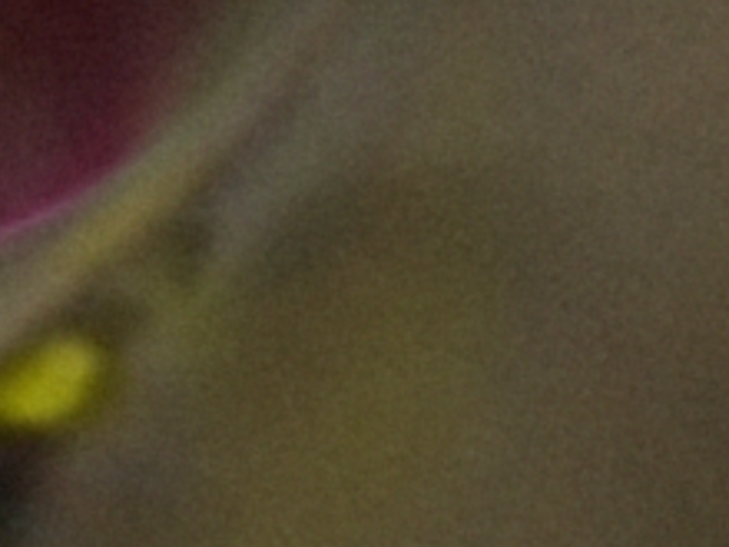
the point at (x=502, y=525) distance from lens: 40 centimetres
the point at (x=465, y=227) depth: 39 centimetres
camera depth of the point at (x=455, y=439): 39 centimetres
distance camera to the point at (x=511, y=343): 39 centimetres
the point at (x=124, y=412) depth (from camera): 39 centimetres
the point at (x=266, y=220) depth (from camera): 39 centimetres
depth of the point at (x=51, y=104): 43 centimetres
